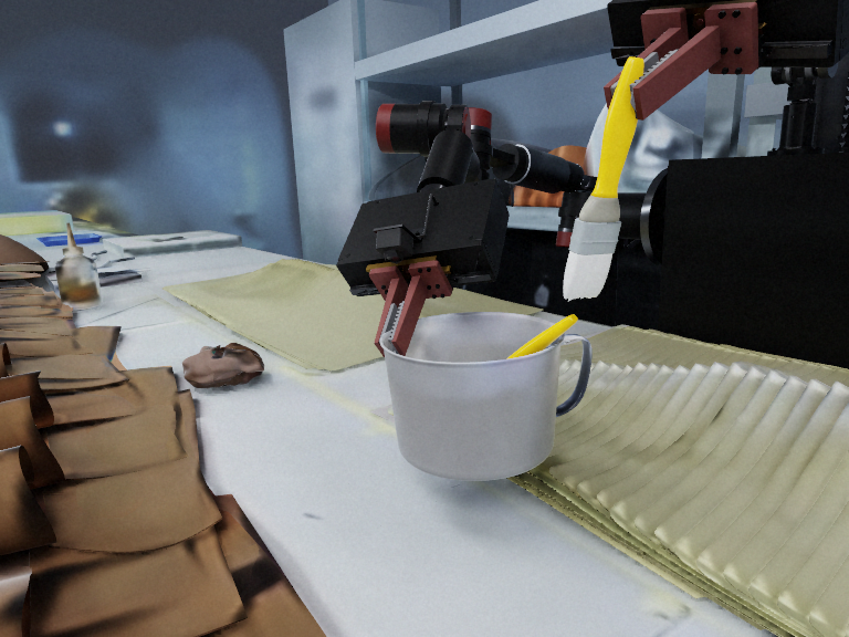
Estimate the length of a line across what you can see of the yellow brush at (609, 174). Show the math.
Actual size ≈ 13.8 cm
Endpoints: (579, 297), (639, 57)
Size in pixels = √((639 - 579)² + (297 - 57)²) = 247 px
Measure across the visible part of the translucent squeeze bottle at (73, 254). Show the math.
Actual size ≈ 19.2 cm
Endpoints: (68, 223), (83, 310)
Size in pixels = √((83 - 68)² + (310 - 223)²) = 88 px
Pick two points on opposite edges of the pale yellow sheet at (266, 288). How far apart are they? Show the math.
Actual size ≈ 30.3 cm
Endpoints: (192, 306), (328, 274)
Size in pixels = √((328 - 192)² + (306 - 274)²) = 140 px
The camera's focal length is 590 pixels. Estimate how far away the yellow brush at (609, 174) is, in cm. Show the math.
Distance from the camera = focal length · actual size / size in pixels = 590 · 13.8 / 247 = 33.0 cm
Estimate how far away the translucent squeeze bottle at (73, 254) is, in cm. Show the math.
Distance from the camera = focal length · actual size / size in pixels = 590 · 19.2 / 88 = 128.7 cm
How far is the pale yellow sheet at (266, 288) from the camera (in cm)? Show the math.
Distance from the camera = focal length · actual size / size in pixels = 590 · 30.3 / 140 = 127.7 cm
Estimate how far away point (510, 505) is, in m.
0.483
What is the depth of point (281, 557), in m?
0.428
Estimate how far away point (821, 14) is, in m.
0.305
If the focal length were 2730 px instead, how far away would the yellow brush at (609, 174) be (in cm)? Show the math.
Distance from the camera = focal length · actual size / size in pixels = 2730 · 13.8 / 247 = 152.5 cm
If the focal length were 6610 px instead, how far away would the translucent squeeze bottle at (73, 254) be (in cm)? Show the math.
Distance from the camera = focal length · actual size / size in pixels = 6610 · 19.2 / 88 = 1442.2 cm
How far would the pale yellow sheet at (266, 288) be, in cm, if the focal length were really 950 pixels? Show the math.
Distance from the camera = focal length · actual size / size in pixels = 950 · 30.3 / 140 = 205.6 cm
